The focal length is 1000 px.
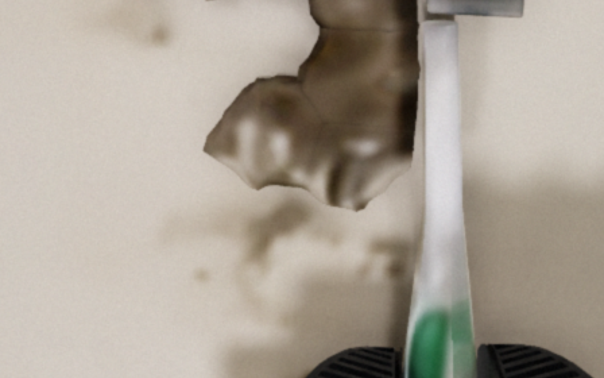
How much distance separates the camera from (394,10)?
170 mm

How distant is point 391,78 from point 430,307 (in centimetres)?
4.1

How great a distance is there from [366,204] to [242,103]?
3.0cm

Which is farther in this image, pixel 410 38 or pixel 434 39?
pixel 410 38

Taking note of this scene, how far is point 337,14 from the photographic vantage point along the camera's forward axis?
170 millimetres

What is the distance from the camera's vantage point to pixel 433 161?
0.152 meters

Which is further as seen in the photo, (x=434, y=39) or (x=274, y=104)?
(x=274, y=104)

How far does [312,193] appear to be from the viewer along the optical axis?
0.188m

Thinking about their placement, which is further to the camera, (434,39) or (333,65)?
(333,65)

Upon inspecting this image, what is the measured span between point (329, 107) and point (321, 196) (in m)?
0.019

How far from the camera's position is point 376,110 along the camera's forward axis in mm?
178

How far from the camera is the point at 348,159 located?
18.2 centimetres

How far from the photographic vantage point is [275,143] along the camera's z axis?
0.181 meters

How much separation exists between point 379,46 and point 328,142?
0.020m

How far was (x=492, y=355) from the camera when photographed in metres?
0.172

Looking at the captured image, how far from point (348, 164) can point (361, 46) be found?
23mm

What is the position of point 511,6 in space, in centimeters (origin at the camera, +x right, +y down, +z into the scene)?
(3.1, -2.7, 14.8)

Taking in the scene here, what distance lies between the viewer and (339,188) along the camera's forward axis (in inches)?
7.27

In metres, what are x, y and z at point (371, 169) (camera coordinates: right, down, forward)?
(0.013, -0.004, 0.183)

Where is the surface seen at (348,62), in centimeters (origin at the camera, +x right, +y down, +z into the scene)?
(0.8, -2.2, 17.3)
